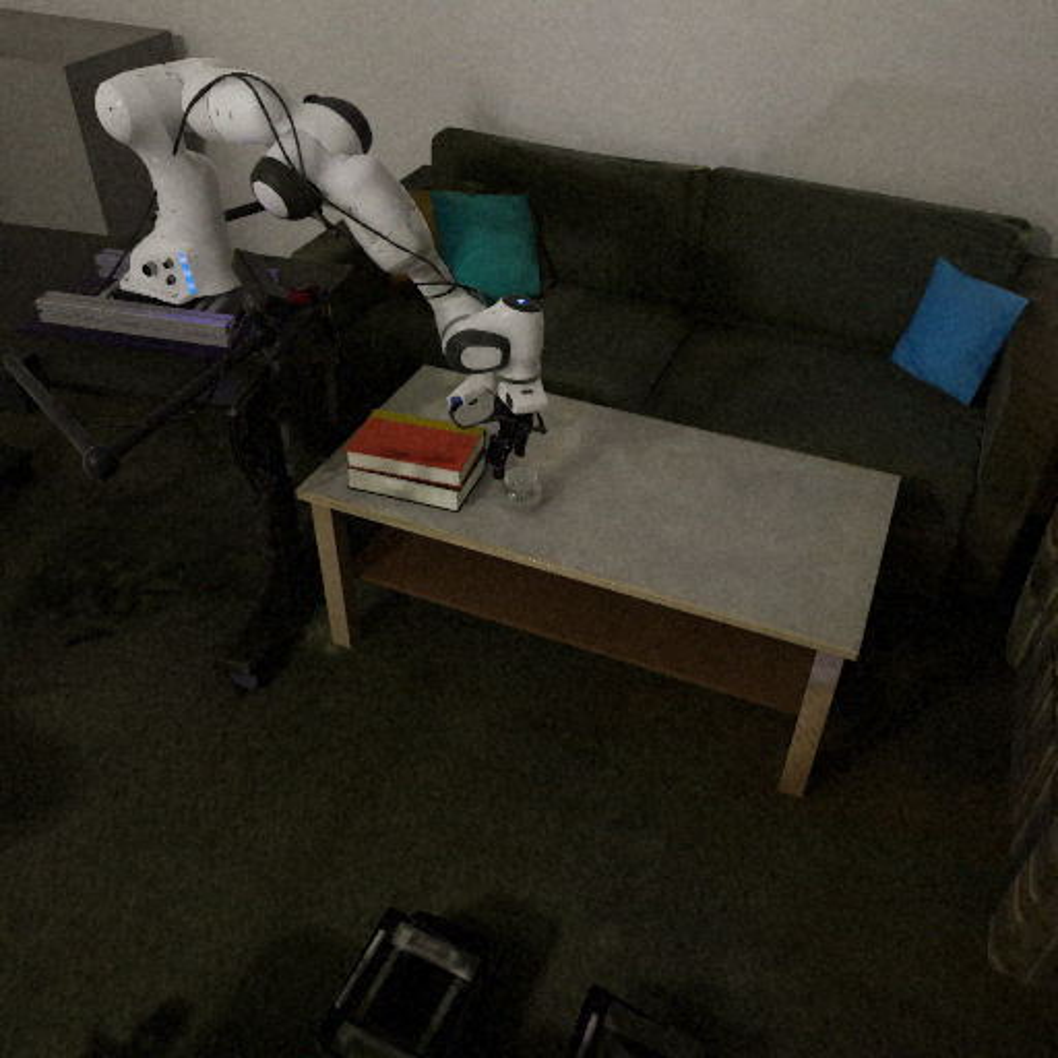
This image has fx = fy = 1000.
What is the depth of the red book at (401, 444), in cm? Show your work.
Actual span ≈ 24.9 cm
Edges: (355, 435), (477, 459)
Apparent span = √((477 − 355)² + (459 − 435)²) = 124 px
Depth = focal length × actual span / apparent span = 1000 × 24.9 / 124 = 200.8 cm
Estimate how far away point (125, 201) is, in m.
3.073
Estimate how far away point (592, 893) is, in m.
1.811
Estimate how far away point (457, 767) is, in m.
2.025
